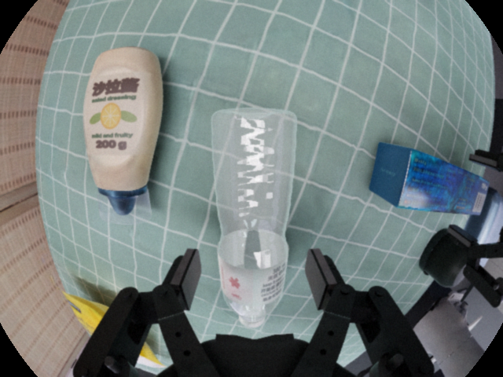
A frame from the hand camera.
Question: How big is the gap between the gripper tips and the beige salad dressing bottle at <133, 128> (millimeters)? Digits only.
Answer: 127

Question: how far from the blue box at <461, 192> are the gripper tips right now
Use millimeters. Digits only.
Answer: 232

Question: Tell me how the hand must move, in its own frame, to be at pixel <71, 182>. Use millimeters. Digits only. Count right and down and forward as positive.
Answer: (-222, -40, 57)

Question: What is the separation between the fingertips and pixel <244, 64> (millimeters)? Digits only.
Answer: 153

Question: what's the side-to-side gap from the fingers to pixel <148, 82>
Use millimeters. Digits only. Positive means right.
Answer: -76

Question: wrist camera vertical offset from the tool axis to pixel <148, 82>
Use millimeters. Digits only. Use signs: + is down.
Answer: -123

